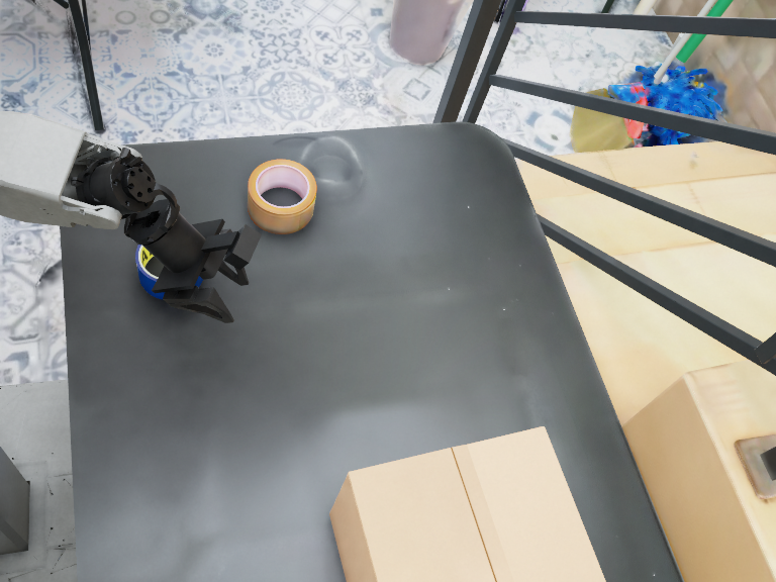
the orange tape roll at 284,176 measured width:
10.0 cm
